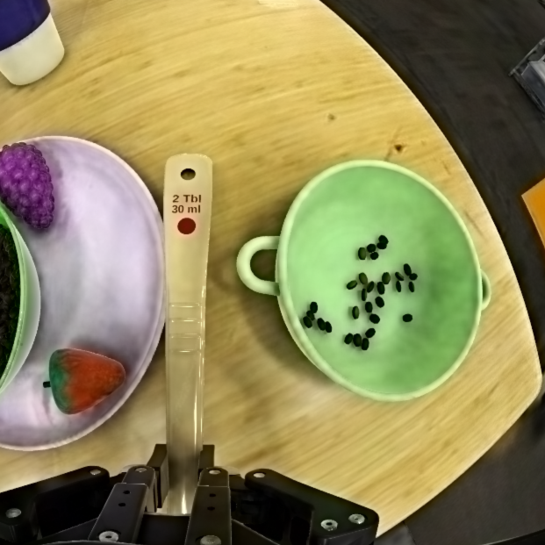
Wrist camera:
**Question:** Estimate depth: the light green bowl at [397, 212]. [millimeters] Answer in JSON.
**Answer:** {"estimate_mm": 249}

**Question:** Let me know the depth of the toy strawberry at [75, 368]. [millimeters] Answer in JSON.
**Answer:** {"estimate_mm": 160}

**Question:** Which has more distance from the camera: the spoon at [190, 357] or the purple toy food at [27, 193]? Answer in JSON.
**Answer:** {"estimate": "purple toy food"}

